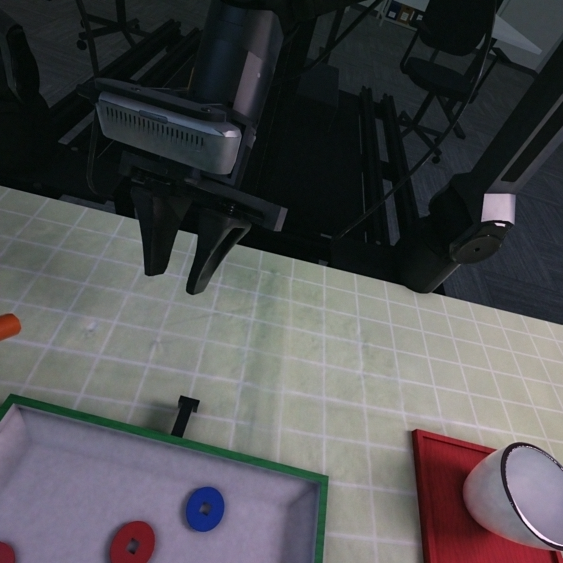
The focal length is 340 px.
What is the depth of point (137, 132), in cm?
18.7
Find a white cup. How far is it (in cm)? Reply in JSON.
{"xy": [516, 499], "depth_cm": 32.4}
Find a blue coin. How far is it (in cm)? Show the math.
Pixel: (211, 522)
Endpoints: (186, 509), (224, 509)
Apparent span = 224 - 186 = 38 px
Physical span ≈ 3.0 cm
Distance = focal length × physical span / apparent span = 340 × 3.0 / 38 = 26.8 cm
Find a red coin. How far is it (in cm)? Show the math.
Pixel: (145, 537)
Endpoints: (112, 541), (155, 541)
Apparent span = 155 - 112 = 43 px
Physical span ≈ 3.0 cm
Distance = focal length × physical span / apparent span = 340 × 3.0 / 43 = 23.7 cm
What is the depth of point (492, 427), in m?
0.40
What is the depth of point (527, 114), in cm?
32.6
